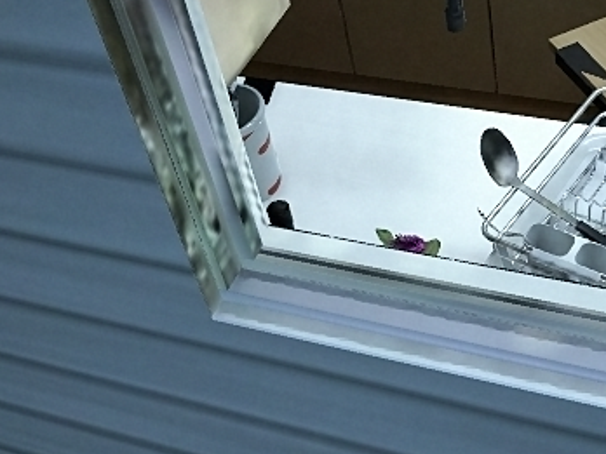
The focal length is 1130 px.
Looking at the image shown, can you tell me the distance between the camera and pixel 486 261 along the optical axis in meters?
1.694

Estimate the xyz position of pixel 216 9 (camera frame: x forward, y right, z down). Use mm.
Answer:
(1388, -104, -265)

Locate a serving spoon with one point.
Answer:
(505, 155)

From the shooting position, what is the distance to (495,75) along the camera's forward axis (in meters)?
3.235

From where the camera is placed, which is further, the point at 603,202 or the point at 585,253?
the point at 603,202

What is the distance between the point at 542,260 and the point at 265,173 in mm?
546

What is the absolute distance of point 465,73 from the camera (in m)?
3.253

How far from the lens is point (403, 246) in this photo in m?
1.528

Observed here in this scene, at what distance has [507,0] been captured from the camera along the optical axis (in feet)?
9.861

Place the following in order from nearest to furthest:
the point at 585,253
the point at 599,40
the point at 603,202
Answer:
the point at 585,253 → the point at 603,202 → the point at 599,40

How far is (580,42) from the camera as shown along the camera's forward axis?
2.383 m

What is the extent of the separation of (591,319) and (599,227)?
1.996 ft

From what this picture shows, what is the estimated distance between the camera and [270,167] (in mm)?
1897

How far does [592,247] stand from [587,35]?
996 millimetres

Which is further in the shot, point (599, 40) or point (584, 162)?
point (599, 40)

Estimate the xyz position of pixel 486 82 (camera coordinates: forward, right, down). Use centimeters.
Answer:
(324.3, 53.3, -42.1)

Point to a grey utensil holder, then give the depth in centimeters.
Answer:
(587, 268), 149.9 centimeters

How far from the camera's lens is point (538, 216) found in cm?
175.7

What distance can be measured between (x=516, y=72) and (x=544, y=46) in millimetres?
135
